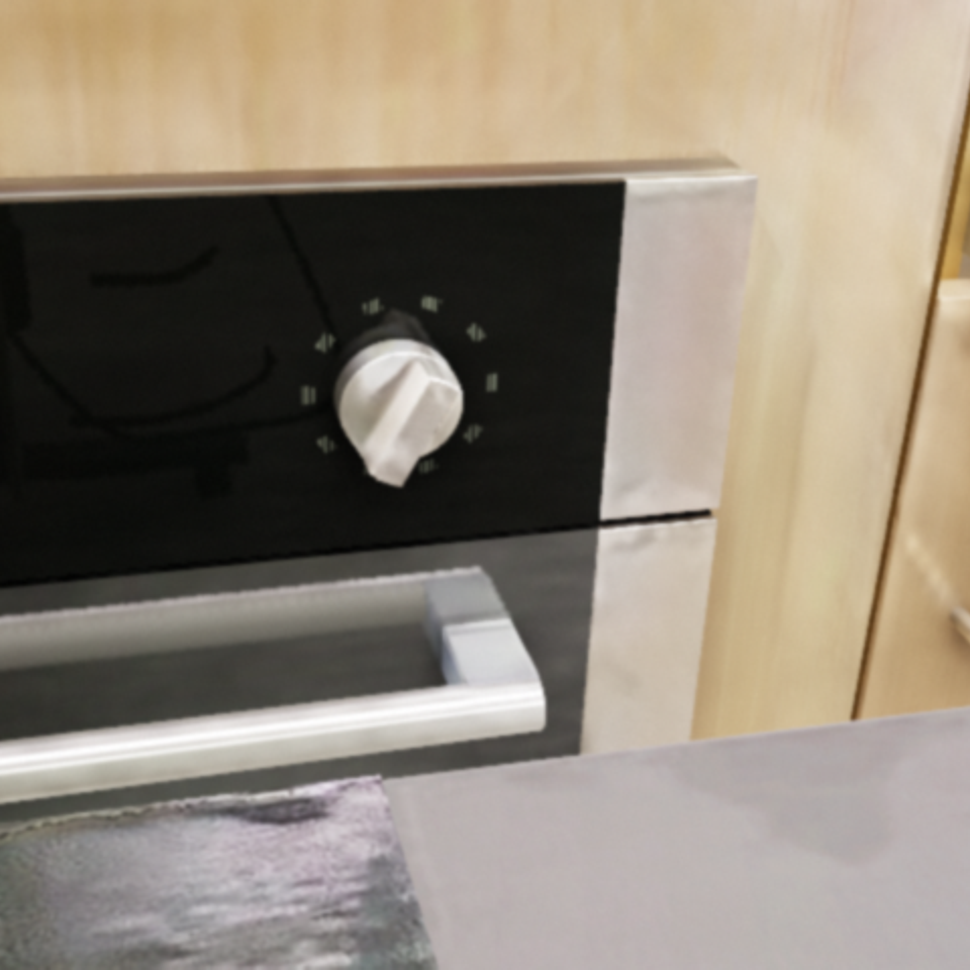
Depth to the control knob, please.
1) 43.7cm
2) 74.6cm
=> 1
Tell me if the control knob would slide into a 8cm opening without touching the sides.
1) No
2) Yes
=> 2
